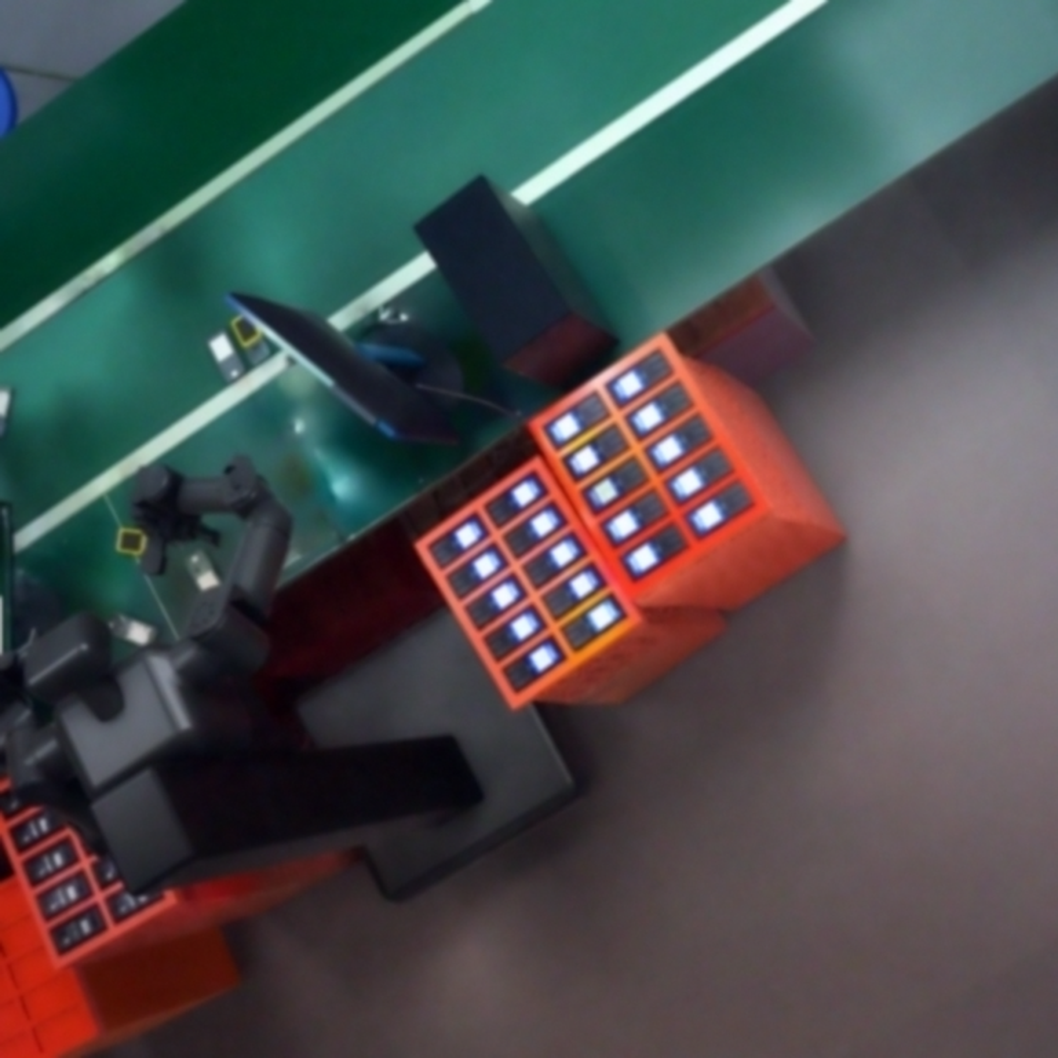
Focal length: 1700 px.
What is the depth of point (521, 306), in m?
3.161
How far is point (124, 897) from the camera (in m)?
3.510
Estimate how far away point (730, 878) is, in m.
4.062
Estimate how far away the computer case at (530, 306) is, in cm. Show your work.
Real size ≈ 44.3 cm
Edge pixels: (456, 192), (575, 376)
Size in pixels = sqrt((575 - 456)^2 + (376 - 192)^2) = 219 px
Depth = focal length * real size / size in pixels = 1700 * 44.3 / 219 = 343.9 cm
